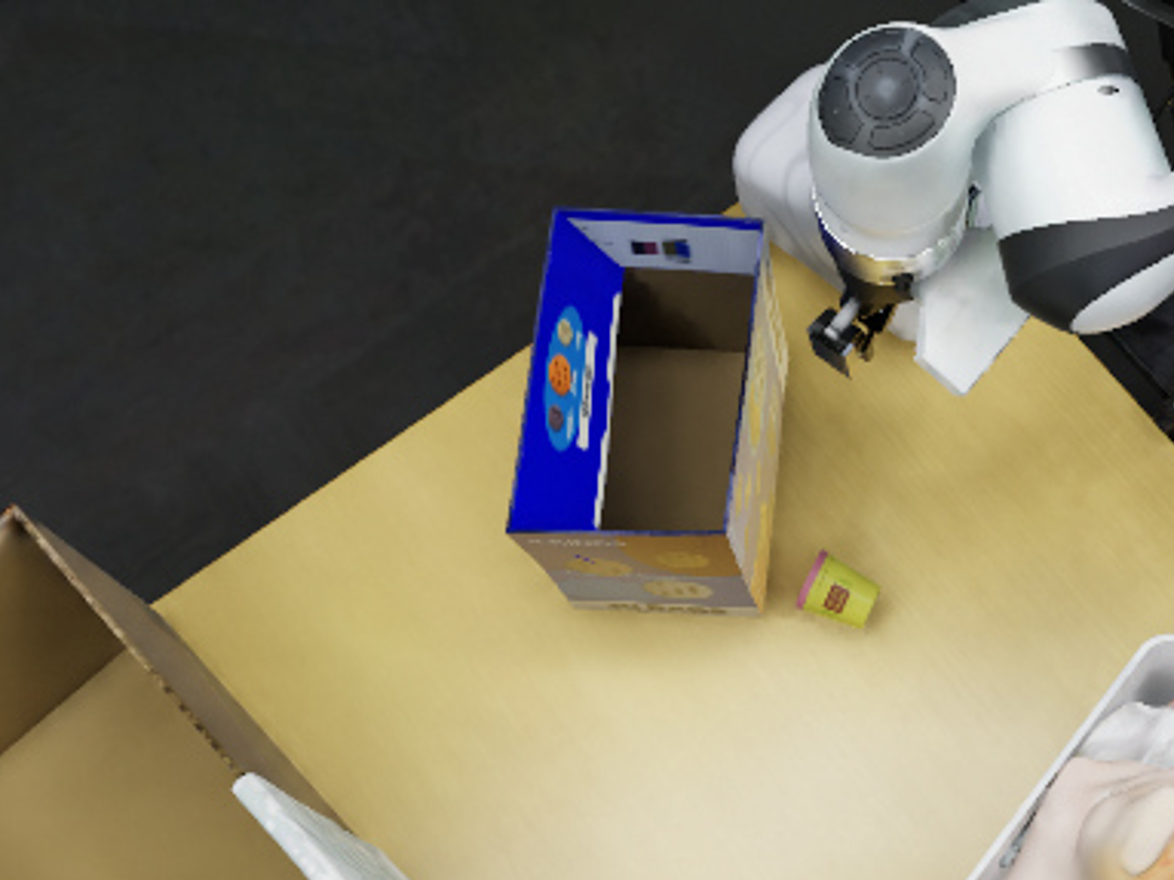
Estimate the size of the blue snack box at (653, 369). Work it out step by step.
Physical span ~ 30.9 cm
Opposite edges: (631, 609), (669, 211)
Apparent span = sqrt((669 - 631)**2 + (609 - 211)**2) = 400 px
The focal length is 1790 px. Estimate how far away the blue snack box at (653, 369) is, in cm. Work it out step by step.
Depth = focal length * physical span / apparent span = 1790 * 30.9 / 400 = 138.3 cm
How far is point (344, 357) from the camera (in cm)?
240.3
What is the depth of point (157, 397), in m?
2.414
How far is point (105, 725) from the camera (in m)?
1.470
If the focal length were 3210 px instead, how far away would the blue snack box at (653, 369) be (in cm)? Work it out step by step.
Depth = focal length * physical span / apparent span = 3210 * 30.9 / 400 = 248.0 cm
